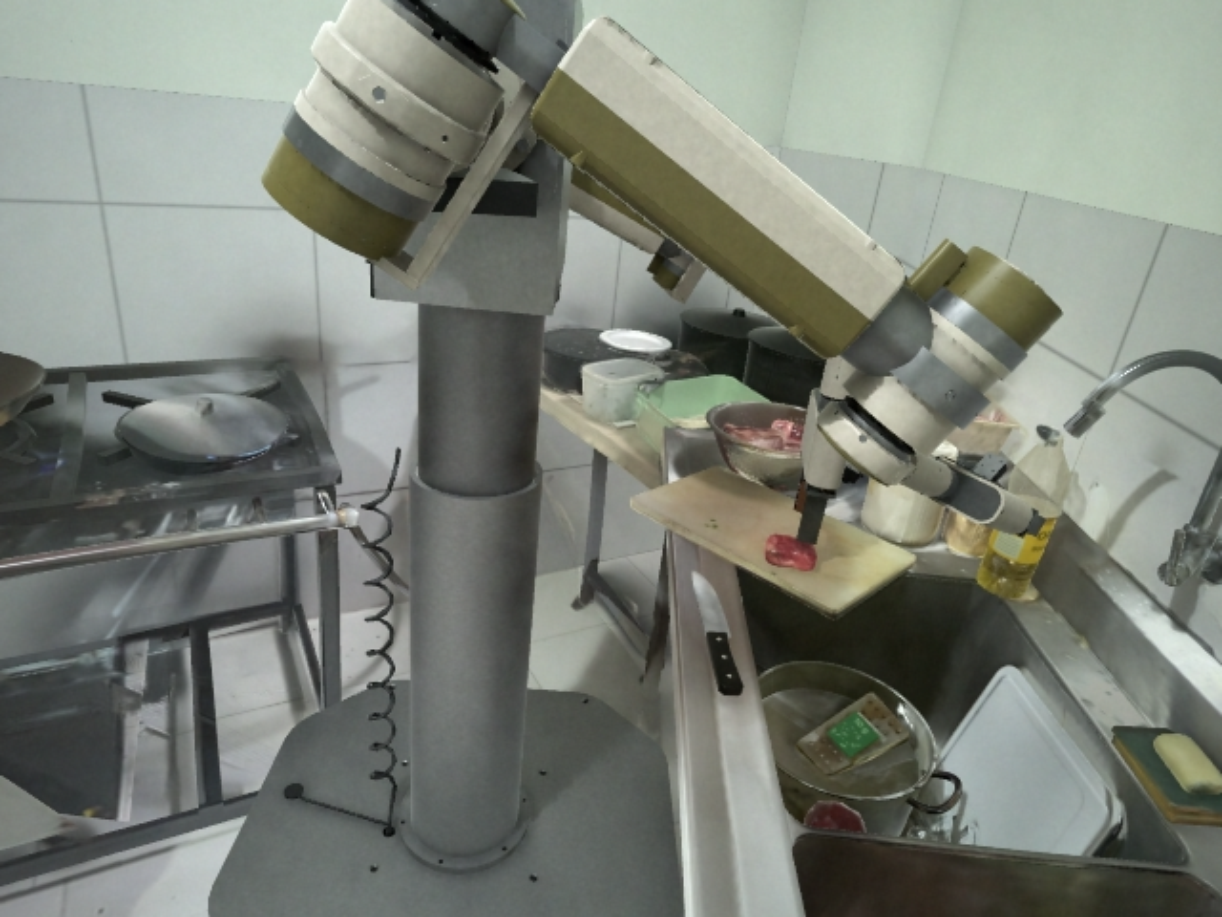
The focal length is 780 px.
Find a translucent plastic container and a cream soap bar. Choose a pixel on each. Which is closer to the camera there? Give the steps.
Translucent plastic container: pixel (615, 373), depth ≈ 177.3 cm
Cream soap bar: pixel (1171, 747), depth ≈ 79.3 cm
Compare the depths: 79.3 < 177.3
Closer to the camera: cream soap bar
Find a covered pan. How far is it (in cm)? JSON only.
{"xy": [182, 444], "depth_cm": 126.9}
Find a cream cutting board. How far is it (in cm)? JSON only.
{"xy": [699, 516], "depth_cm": 118.5}
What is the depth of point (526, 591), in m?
0.960
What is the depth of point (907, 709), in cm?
109.5
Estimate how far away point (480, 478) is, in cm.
86.2
